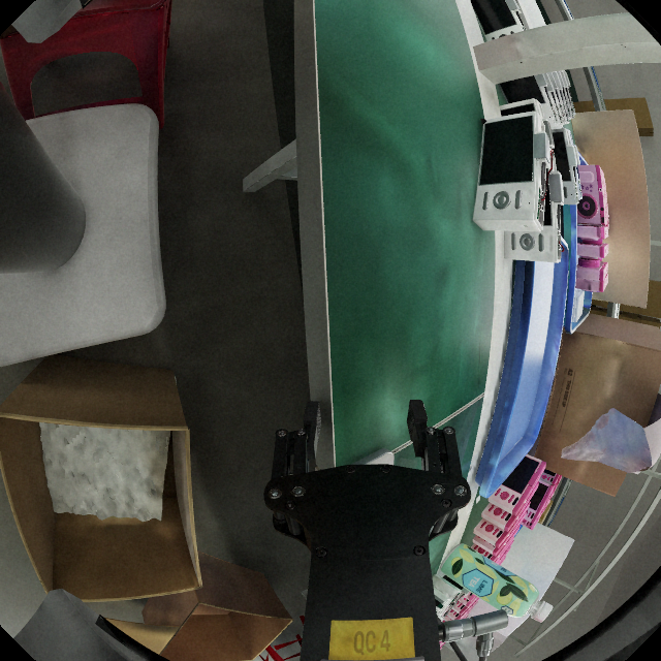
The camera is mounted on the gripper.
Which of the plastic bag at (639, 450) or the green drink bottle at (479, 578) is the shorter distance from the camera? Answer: The closer one is the plastic bag.
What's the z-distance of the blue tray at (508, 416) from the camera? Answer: Roughly 298 mm from the viewpoint.
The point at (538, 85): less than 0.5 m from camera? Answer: yep
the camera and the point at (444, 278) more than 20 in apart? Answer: nope
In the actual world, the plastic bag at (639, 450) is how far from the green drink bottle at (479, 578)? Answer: It comes to 307 mm.
